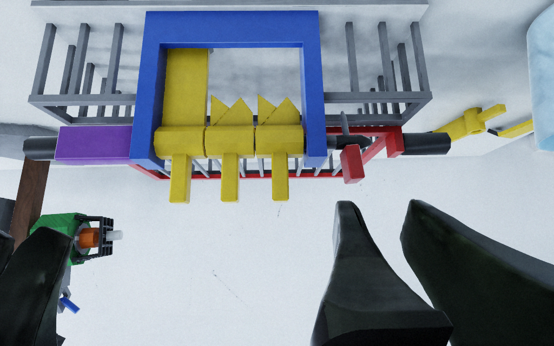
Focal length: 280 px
Is the closest approach of the TCP's axis to the yellow toothed cylinder located at (287, 132) within 1in? (yes/no)
Answer: No
Quick one: lateral offset from the jaws to the purple block located at (112, 142)?
Answer: 5.1in left
distance from fingertips to the linchpin located at (348, 160)?
Answer: About 1.5in
What lateral correction lines the TCP up with the spot at pixel (294, 297)?
Answer: 0.5in left
The black slatted bracket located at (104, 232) is on the left or the right of the end effector?
Answer: Left
If the hand keeps moving straight where it points, how far until the fingertips are level with the purple block located at (112, 142)?
Answer: About 1.7in
How far is the spot at pixel (255, 248) from where the fingertips are?
Answer: About 14.8in
